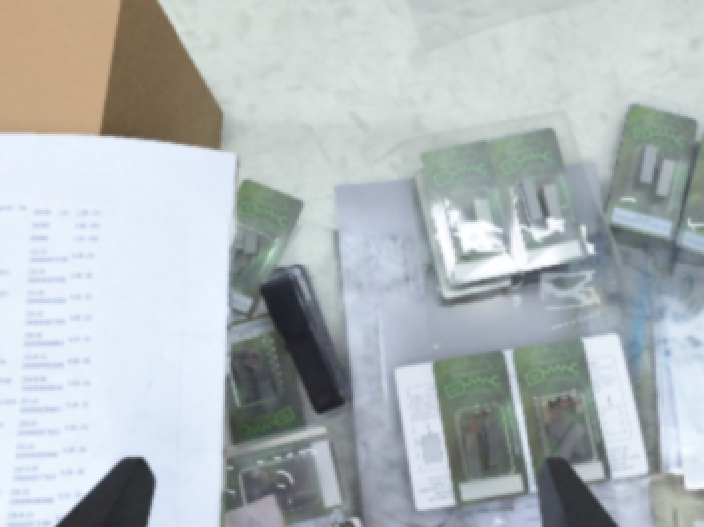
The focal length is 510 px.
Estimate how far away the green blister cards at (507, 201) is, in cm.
39.2
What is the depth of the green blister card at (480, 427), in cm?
36.8
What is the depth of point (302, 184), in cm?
42.1
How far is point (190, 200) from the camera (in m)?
0.261
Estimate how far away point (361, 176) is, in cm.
42.2
